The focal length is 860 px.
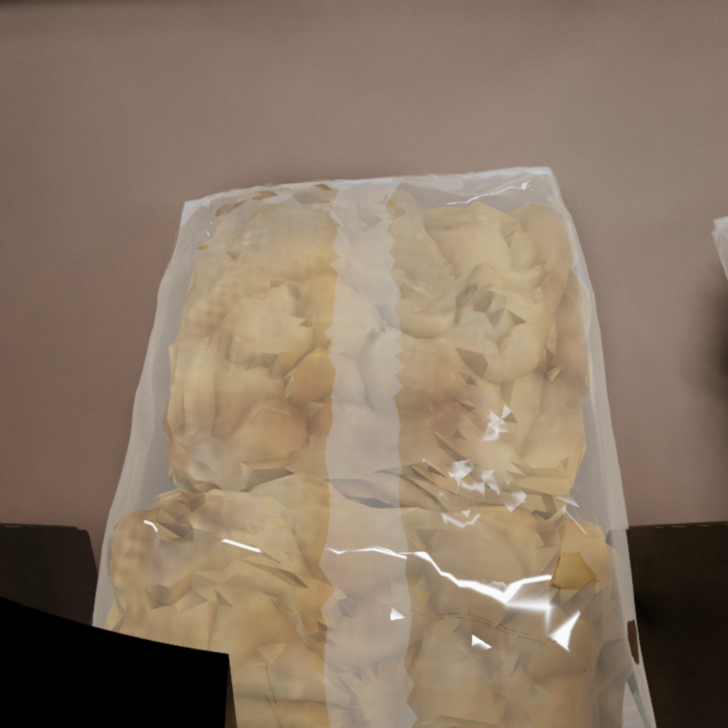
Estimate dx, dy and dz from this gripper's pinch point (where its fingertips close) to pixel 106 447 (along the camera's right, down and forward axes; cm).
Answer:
(-4.3, -1.2, 3.0)

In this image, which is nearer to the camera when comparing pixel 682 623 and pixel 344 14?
pixel 682 623

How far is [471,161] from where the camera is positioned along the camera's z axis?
0.161m

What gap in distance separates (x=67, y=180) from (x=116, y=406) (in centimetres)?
4.4

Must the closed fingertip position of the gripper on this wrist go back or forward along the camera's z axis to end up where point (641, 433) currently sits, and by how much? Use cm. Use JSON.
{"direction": "forward", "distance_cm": 3.1}

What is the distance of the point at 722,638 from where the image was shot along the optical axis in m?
0.083

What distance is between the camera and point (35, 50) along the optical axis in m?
0.164

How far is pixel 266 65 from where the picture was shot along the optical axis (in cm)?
16.4

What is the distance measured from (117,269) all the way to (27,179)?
2.5cm

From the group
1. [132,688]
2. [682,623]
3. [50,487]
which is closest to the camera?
[132,688]

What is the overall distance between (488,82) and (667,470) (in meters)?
0.079

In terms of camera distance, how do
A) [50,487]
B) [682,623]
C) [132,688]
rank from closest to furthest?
[132,688] < [682,623] < [50,487]

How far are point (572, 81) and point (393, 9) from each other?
37 mm

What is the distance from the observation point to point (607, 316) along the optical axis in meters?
0.156

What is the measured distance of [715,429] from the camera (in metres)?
0.153

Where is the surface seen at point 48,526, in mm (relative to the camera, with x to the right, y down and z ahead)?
(-39, 20, 107)

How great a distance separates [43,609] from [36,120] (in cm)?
9.9

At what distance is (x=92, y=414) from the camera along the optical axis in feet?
0.502

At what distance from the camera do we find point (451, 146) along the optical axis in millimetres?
162

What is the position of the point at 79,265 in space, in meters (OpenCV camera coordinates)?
(-0.052, -0.018, 0.157)

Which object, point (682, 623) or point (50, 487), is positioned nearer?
point (682, 623)

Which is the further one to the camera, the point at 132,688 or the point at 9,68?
the point at 9,68

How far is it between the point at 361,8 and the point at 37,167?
6.9 centimetres

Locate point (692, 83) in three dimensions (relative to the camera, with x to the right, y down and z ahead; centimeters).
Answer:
(6.3, -5.3, 16.4)

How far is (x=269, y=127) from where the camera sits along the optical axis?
0.162 m

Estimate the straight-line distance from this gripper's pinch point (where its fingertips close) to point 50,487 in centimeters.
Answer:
6.0

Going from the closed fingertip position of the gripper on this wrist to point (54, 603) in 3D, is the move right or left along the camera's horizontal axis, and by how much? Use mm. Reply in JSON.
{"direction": "left", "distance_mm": 36}
